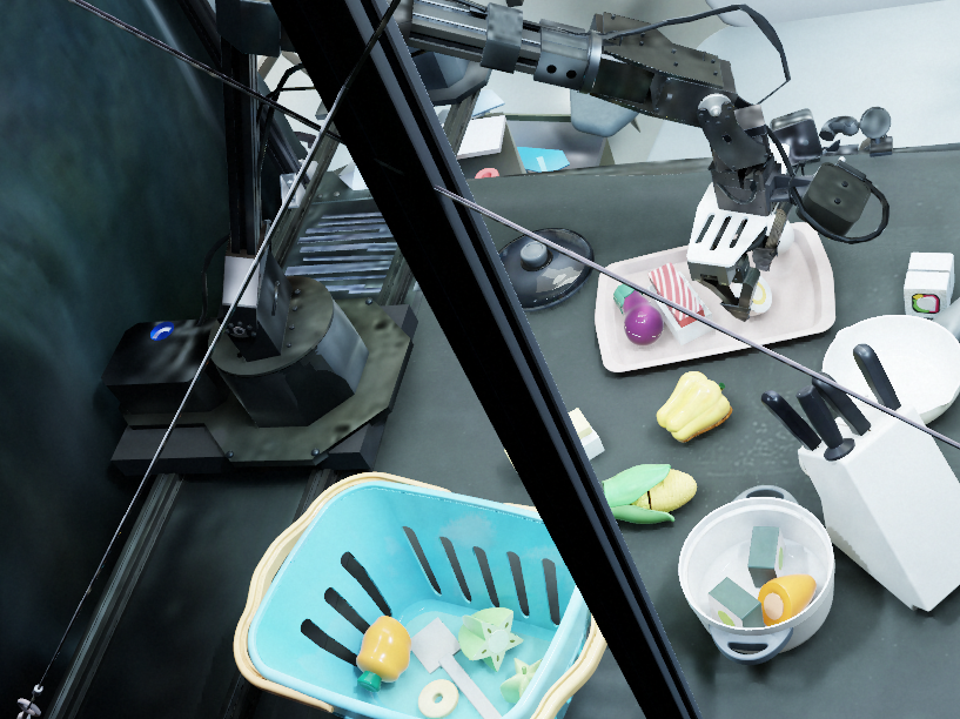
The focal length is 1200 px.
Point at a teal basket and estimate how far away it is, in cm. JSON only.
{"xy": [368, 530], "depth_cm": 96.6}
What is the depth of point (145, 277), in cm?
124.5
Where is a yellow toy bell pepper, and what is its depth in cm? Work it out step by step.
Pixel: (686, 415)
Edge pixels: (675, 438), (713, 382)
Span in the image = √((713 − 675)² + (438 − 382)²) = 68 px
Physical span ≈ 5.8 cm
Distance = focal length × physical span ÷ span in the image = 1200 × 5.8 ÷ 68 = 102.4 cm
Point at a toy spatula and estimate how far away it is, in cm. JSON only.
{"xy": [441, 652], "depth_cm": 97.8}
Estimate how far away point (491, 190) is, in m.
1.345
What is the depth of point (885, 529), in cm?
85.0
